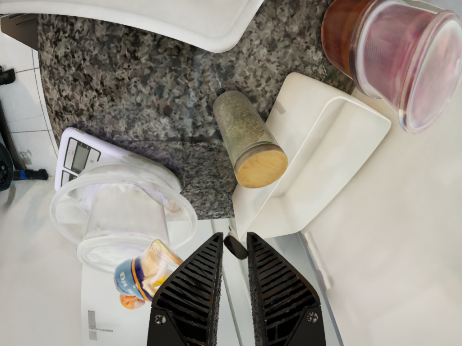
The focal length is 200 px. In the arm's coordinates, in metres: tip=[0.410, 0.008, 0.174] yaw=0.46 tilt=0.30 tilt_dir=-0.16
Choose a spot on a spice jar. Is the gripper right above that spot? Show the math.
Spice jar: at (273, 165)
Where the gripper would land: (194, 87)
Error right in the image: about 0.059 m
Error up in the image: about -0.030 m
Image right, in the arm's axes = (cos(yaw), sin(yaw)) = (cos(0.46), sin(0.46)) = (0.896, 0.444)
Image up, in the arm's axes = (-sin(yaw), cos(yaw)) = (-0.444, 0.896)
Move = error right * image right + error up * image up = 0.059 * (0.896, 0.444) + (-0.030) * (-0.444, 0.896) = (0.066, -0.001) m
New position = tip + move = (0.410, 0.008) + (0.066, -0.001) = (0.476, 0.007) m
Distance to move = sqrt(0.066^2 + (-0.001)^2) = 0.066 m
Lined up (within 0.02 m)? 0.066 >= 0.02, so no
